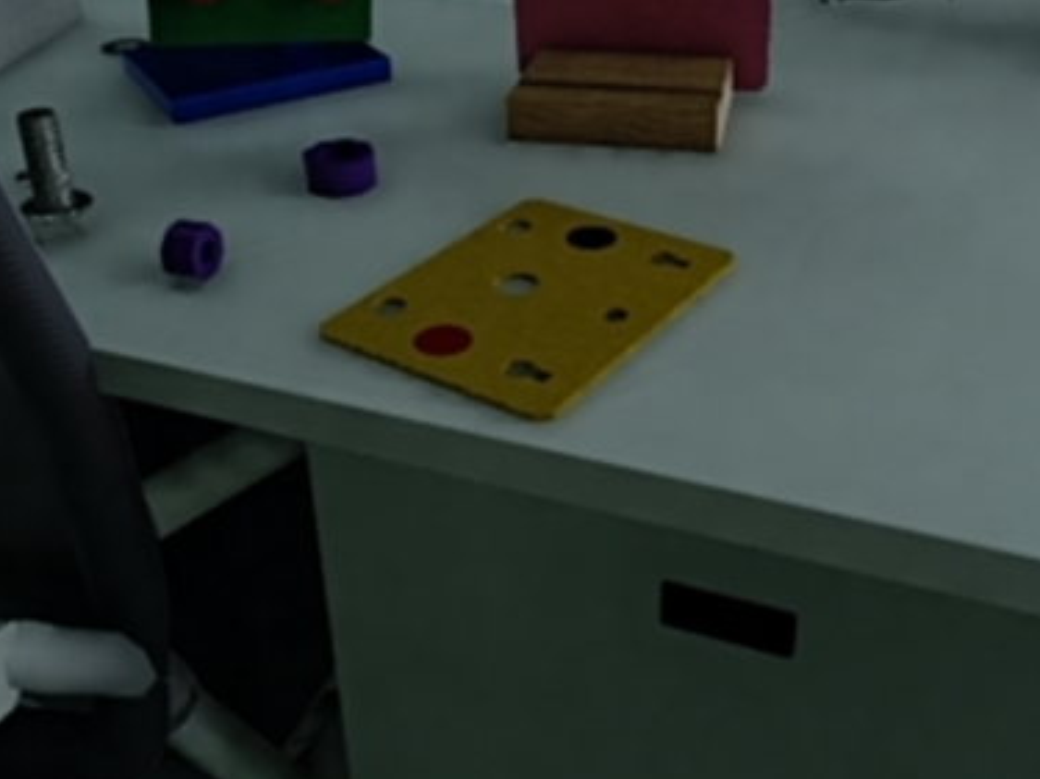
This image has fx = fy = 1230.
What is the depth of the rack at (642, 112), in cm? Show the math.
Real size: about 13.6 cm
Edges: (507, 95), (729, 106)
Size in the image = sqrt((729 - 507)^2 + (106 - 95)^2) = 222 px
Distance = focal length * real size / size in the image = 1230 * 13.6 / 222 = 75.4 cm
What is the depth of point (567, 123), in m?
0.753
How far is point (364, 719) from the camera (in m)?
0.611
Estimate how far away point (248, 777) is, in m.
0.702
